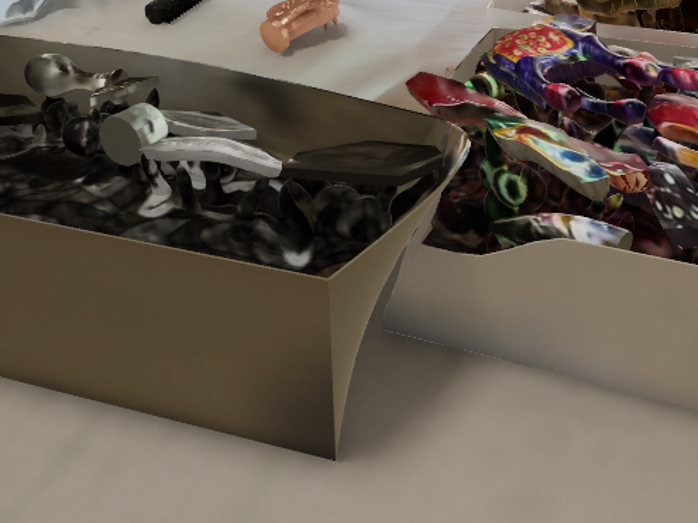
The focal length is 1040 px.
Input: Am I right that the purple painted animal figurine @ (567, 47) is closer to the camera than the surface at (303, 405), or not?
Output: no
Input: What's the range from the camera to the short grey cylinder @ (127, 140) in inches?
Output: around 25.1 in
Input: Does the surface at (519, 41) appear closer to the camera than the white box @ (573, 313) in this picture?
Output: no
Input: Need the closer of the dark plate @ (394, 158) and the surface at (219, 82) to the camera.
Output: the dark plate @ (394, 158)
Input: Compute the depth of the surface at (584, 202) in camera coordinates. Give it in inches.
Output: around 23.0 in
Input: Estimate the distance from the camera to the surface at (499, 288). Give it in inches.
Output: around 23.0 in
